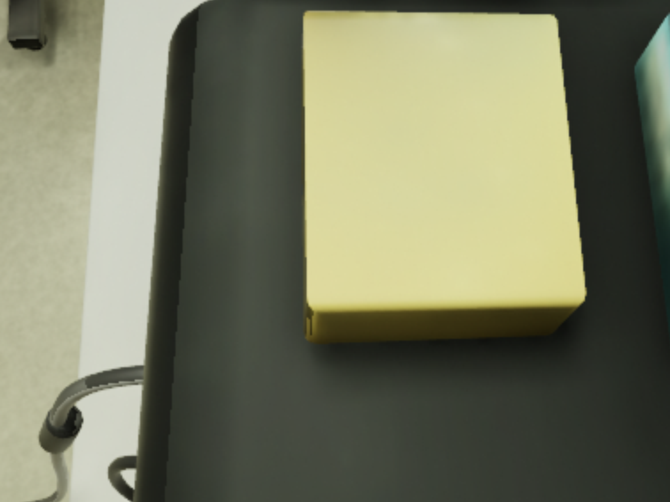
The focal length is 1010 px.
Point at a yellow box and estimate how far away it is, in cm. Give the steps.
Position in the image: (468, 155)
Opposite edges: (440, 12), (444, 338)
Apparent size = sqrt((444 - 440)^2 + (338 - 12)^2) = 326 px
Physical size: about 8.3 cm
Depth = focal length * physical size / apparent size = 1010 * 8.3 / 326 = 25.7 cm
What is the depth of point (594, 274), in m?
0.268
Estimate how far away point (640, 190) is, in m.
0.277
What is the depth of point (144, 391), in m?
0.276
